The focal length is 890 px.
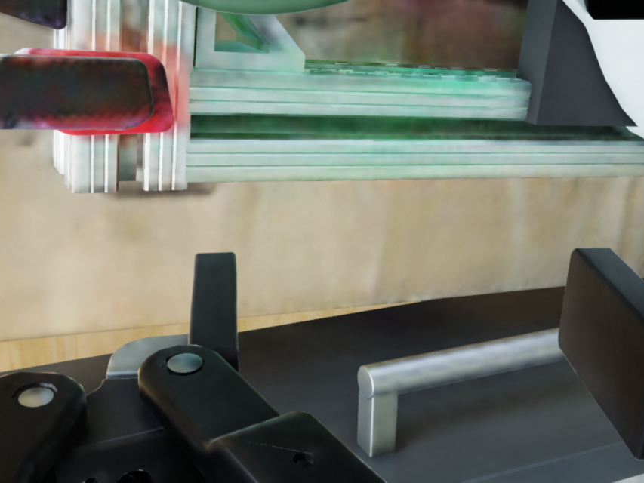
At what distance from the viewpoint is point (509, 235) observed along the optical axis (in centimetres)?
40.3

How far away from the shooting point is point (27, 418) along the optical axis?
0.348 ft

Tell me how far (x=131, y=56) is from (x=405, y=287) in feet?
0.57

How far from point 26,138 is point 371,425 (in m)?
0.16

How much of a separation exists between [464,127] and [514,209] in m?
0.07

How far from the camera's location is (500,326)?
0.46m

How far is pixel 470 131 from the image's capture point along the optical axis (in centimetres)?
34.4

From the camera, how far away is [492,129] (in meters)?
0.35

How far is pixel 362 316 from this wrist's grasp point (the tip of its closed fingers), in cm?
29.5

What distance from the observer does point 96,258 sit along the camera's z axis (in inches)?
12.79

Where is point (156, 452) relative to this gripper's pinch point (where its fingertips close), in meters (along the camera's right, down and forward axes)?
(-0.036, 0.019, -0.059)

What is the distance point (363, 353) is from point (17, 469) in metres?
0.33

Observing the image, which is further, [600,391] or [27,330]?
[27,330]

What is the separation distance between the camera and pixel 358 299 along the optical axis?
0.38 metres

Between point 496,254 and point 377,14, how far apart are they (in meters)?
0.13

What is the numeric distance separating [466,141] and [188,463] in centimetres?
23.4

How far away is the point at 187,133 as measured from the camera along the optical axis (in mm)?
283

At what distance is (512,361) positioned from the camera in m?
0.35

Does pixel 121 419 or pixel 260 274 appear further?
pixel 260 274

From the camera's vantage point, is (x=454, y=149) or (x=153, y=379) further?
(x=454, y=149)

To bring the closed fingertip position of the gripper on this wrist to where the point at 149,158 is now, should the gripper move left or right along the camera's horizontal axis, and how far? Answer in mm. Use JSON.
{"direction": "left", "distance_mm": 69}

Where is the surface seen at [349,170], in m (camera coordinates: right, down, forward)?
(0.009, -0.025, 0.312)

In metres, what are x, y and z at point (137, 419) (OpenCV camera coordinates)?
(-0.024, 0.023, 0.116)

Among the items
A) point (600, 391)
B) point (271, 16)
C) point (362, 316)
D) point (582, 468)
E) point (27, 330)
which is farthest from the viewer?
point (362, 316)

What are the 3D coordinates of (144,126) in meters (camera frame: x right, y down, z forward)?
(-0.054, -0.035, 0.269)

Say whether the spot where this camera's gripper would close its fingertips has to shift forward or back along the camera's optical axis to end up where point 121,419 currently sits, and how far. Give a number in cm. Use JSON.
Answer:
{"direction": "back", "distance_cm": 5.8}

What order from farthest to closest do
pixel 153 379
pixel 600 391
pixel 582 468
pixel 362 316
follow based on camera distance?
1. pixel 362 316
2. pixel 582 468
3. pixel 600 391
4. pixel 153 379
